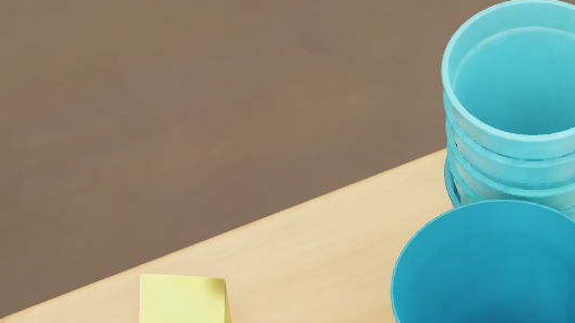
Operator: Of the blue cup at (544,104) and the spot at (36,272), which one is farther from the camera?
[A] the spot at (36,272) [B] the blue cup at (544,104)
Robot: A
Operator: Of the spot at (464,246) and the spot at (231,225), which one is farther from the camera?
[A] the spot at (464,246) [B] the spot at (231,225)
Robot: B
Operator: Of the spot at (43,139) and the spot at (476,133), which one is farther from the camera?
[A] the spot at (43,139) [B] the spot at (476,133)
Robot: A
Operator: distance the spot at (36,272) and the blue cup at (544,104)
[A] 1.36 m [B] 2.04 m [C] 3.05 m
Robot: A
